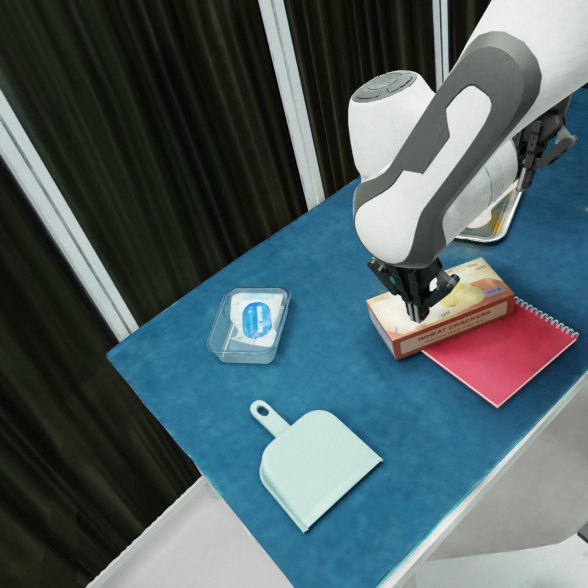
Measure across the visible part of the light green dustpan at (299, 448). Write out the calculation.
Physical span: about 13.4 cm
Endpoints: (262, 483), (335, 416)
Span in the image = sqrt((335 - 262)^2 + (483 - 416)^2) = 99 px
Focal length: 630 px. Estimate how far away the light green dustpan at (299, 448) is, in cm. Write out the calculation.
Depth = focal length * physical span / span in the image = 630 * 13.4 / 99 = 85.3 cm
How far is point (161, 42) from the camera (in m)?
1.012
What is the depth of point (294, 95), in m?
1.243
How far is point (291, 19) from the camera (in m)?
1.169
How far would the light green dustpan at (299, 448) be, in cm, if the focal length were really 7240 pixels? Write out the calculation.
Depth = focal length * physical span / span in the image = 7240 * 13.4 / 99 = 980.0 cm
